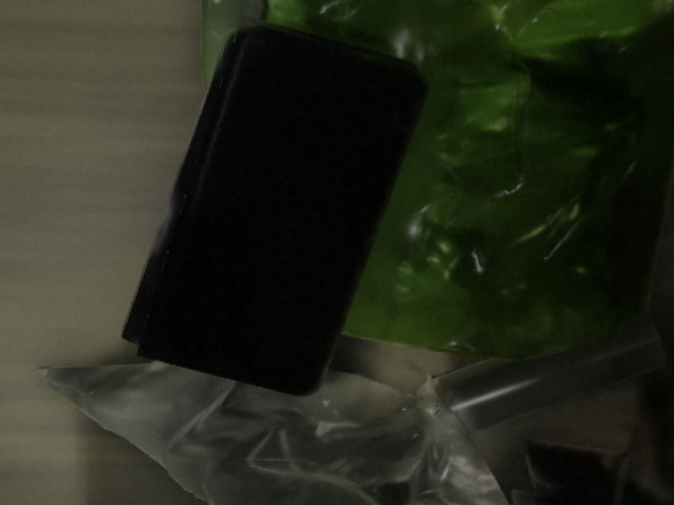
camera range to the grey cylinder at [624, 359]: 0.501 metres
camera-to-black box at [258, 262] distance: 0.431 metres
the black box at [258, 262] / the grey cylinder at [624, 359] distance: 0.190 metres
the spot at pixel [273, 19] depth (from camera): 0.419 metres
distance from camera to the spot at pixel [553, 125]: 0.452 metres
the spot at pixel [360, 445] camera depth: 0.508 metres
depth reading for the spot at pixel [521, 207]: 0.460 metres
farther object (the spot at pixel [349, 332] | the spot at pixel [261, 250]): The spot at pixel [349, 332]
